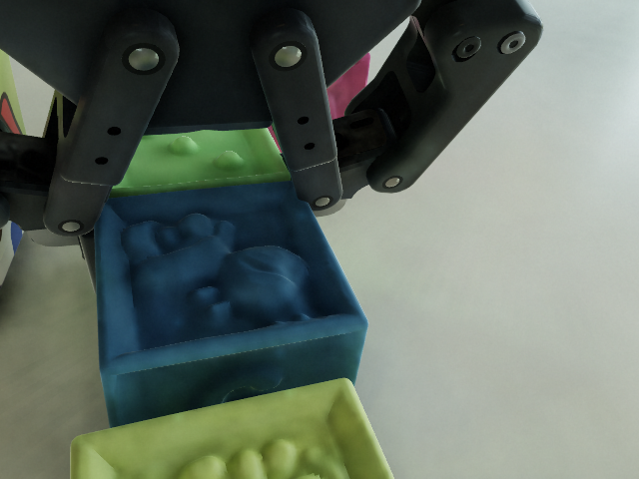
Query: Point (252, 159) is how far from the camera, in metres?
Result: 0.175
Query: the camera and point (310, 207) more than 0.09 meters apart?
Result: Yes.
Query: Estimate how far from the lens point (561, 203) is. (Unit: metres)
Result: 0.279
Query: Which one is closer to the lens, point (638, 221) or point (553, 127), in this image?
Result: point (638, 221)
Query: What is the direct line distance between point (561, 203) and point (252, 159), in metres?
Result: 0.169
